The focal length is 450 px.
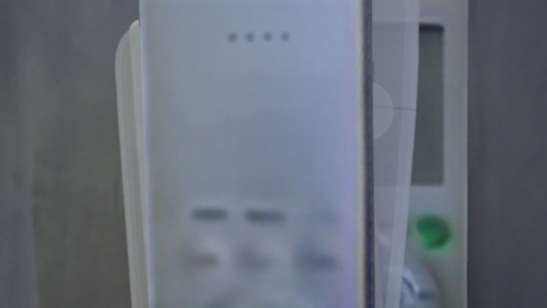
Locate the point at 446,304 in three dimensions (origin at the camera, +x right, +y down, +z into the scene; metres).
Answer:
(0.057, 0.049, 0.149)

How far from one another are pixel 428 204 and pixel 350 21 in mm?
74

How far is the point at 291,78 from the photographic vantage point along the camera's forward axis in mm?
99

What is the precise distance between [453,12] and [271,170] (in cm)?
8.8

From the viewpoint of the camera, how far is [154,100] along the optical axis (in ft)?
0.321

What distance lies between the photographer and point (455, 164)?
0.146 meters

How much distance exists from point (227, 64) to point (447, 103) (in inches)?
3.19

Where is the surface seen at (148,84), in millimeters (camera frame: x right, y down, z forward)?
(-27, -15, 98)

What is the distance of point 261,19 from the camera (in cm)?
9.8

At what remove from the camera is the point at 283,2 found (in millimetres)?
98

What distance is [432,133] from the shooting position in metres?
0.146

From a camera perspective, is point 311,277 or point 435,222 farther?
point 435,222

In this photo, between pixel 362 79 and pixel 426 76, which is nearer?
pixel 362 79

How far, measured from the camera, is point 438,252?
0.484ft

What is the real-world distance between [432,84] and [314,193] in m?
0.069

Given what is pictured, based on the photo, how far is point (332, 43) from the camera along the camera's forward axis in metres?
0.099

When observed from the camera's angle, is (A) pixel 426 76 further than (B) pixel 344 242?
Yes

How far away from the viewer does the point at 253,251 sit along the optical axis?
10.0cm

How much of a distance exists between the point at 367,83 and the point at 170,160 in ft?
0.153

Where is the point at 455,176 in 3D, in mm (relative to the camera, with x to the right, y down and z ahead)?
(59, 7, 146)

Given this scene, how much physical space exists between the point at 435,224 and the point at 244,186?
0.255 feet
